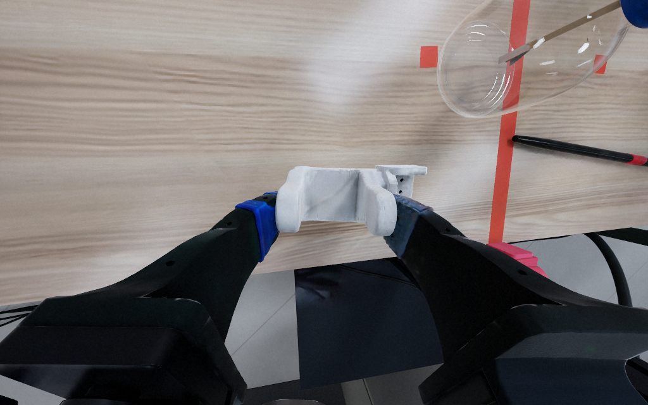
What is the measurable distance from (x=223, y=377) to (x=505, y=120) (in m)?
0.323

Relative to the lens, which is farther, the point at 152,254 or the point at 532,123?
the point at 532,123

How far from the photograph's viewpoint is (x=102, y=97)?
0.173m

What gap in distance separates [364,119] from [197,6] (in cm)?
16.6

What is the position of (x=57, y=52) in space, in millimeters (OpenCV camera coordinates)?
(-203, -114, 163)

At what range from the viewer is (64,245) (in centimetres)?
18.7

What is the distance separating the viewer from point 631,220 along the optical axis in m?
0.300

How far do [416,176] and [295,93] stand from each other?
15.0cm

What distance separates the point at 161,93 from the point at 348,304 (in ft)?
1.652

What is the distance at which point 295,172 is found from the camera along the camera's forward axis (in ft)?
0.441

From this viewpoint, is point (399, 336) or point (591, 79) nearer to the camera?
point (591, 79)

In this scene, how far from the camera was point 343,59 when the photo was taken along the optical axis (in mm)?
199

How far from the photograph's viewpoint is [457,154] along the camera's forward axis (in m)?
0.236

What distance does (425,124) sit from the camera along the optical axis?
0.224m

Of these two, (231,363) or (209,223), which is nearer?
(231,363)

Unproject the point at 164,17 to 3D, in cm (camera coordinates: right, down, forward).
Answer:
(-12.7, -14.7, 17.1)

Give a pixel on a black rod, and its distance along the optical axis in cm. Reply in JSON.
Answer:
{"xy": [633, 161], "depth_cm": 26.6}

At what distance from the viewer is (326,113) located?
0.205m
